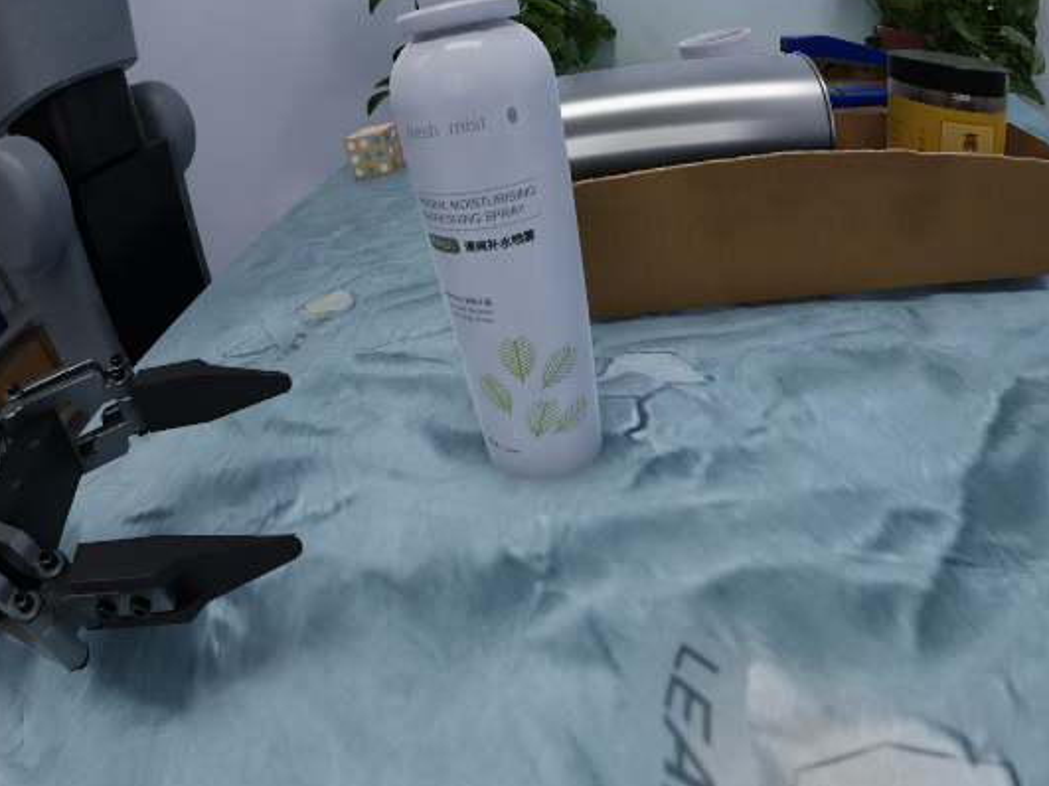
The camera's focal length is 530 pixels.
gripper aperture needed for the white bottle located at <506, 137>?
around 42 mm
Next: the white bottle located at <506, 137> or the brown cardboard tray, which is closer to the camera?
the white bottle
